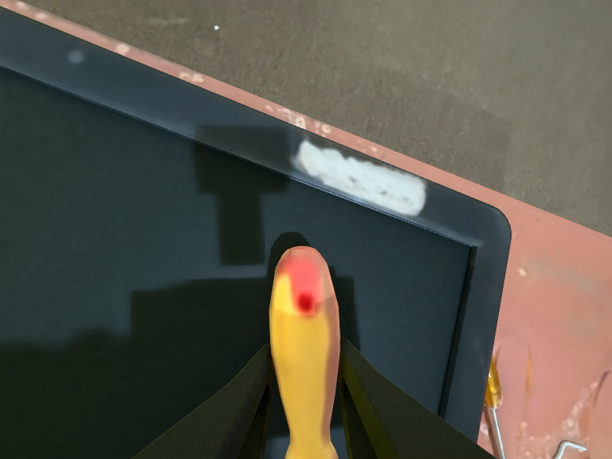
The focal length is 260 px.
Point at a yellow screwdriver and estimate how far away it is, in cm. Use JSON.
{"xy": [315, 330], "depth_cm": 9.3}
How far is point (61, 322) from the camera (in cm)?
11.3
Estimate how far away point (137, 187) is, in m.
0.126
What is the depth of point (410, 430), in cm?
5.1
